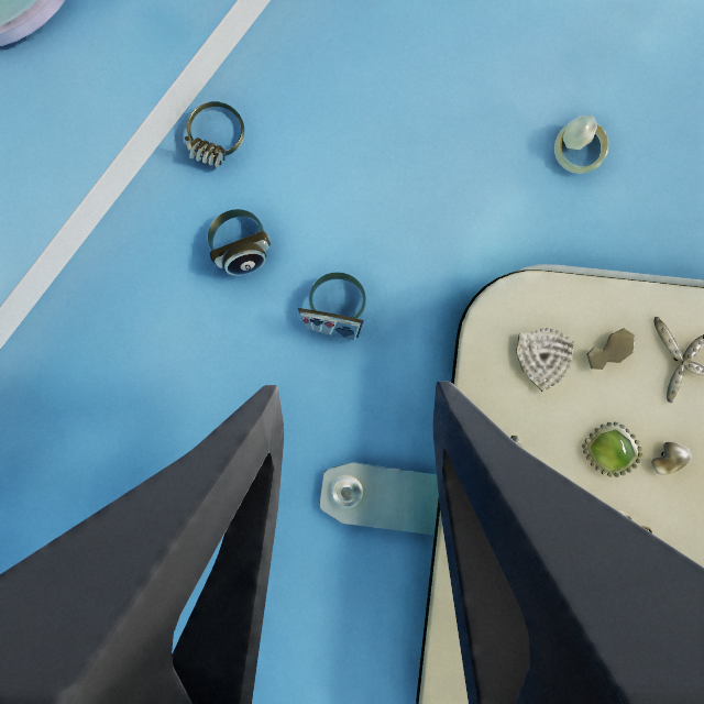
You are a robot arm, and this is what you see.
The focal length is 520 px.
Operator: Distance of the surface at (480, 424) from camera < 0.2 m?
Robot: Yep.
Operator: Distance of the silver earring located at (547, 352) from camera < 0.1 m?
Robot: Nope.
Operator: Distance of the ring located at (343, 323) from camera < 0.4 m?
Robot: Yep.
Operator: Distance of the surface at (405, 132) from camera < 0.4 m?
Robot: Yep.
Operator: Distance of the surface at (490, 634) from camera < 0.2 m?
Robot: Yep.
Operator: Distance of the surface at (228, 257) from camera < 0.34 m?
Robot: Yep.
